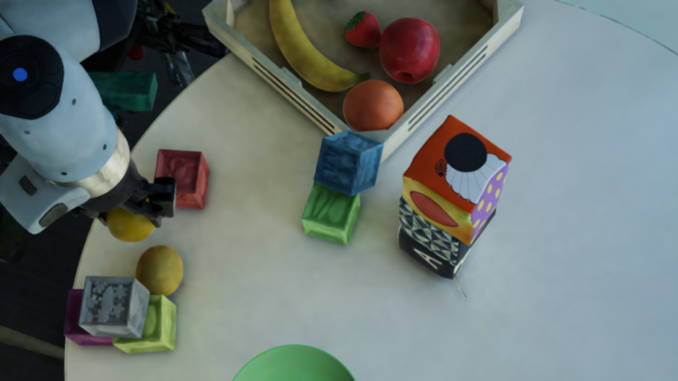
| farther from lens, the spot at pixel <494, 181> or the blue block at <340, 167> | blue block at <340, 167> |
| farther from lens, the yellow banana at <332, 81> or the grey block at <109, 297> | yellow banana |
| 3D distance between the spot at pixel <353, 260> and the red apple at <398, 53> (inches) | 10 |
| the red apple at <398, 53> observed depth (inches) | 43 |
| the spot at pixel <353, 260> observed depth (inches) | 43 |
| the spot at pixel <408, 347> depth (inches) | 41 |
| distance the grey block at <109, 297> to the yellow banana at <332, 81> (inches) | 15 |
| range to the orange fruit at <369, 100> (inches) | 42 |
